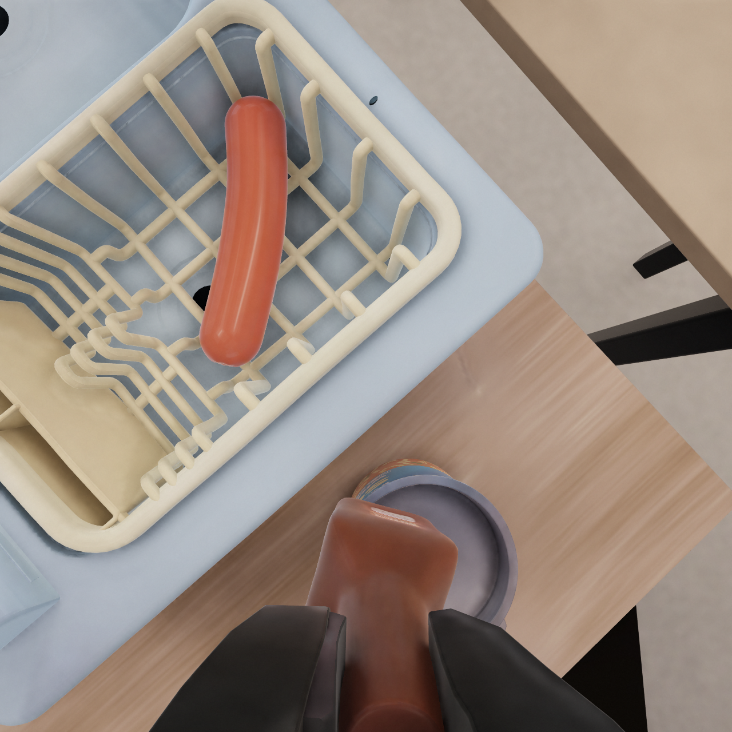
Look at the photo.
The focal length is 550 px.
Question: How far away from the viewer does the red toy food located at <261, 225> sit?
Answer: I'd say 22.4cm.

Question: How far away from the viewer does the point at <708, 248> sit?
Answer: I'd say 31.9cm.

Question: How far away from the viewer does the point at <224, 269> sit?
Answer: I'd say 22.2cm.

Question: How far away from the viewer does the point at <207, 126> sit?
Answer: I'd say 24.3cm.

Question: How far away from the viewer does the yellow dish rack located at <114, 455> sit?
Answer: I'd say 20.6cm.

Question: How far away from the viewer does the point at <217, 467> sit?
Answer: I'd say 19.1cm.

